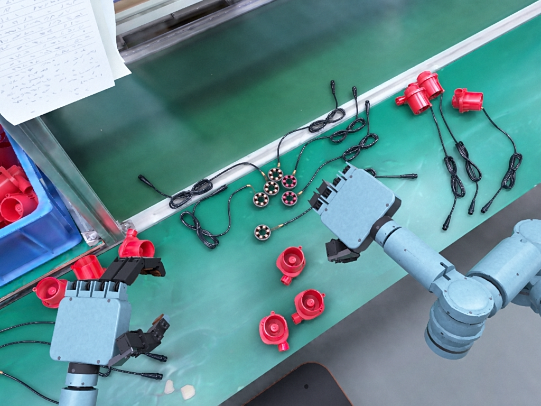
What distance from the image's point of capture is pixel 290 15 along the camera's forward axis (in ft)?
4.155

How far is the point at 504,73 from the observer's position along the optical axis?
3.933 feet

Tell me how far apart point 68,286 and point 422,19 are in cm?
118.2

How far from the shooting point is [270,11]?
126.9 cm

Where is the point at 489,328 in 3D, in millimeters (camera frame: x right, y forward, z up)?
(830, 1657, -475)

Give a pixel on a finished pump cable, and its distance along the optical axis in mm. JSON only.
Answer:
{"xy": [465, 151], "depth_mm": 1081}

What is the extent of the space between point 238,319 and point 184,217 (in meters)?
0.257

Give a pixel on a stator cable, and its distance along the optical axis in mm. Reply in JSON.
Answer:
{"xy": [188, 194], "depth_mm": 990}

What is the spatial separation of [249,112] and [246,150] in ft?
0.377

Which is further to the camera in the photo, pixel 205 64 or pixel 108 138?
pixel 205 64

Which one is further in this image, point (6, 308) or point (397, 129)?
point (397, 129)

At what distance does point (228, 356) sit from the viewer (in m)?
0.864

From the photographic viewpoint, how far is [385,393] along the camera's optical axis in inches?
60.85

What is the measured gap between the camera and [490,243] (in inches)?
70.87

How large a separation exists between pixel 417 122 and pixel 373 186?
528 mm

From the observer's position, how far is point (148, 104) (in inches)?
43.94

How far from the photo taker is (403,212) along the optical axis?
1011 mm

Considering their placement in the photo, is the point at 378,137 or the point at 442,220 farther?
the point at 378,137

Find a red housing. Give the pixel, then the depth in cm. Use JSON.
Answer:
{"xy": [475, 99], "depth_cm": 108.4}

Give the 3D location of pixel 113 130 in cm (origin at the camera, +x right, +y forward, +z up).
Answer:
(-38.8, 108.0, 17.9)
